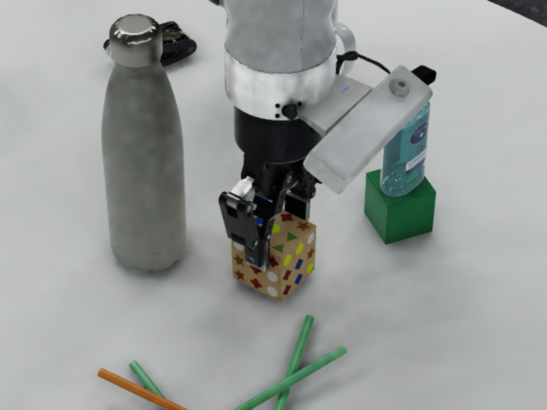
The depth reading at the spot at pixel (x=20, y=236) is 1.51m.
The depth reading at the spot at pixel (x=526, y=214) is 1.53m.
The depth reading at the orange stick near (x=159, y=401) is 1.33m.
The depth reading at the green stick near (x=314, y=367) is 1.36m.
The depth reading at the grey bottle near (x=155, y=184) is 1.40m.
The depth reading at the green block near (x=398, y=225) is 1.49m.
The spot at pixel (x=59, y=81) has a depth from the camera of 1.68m.
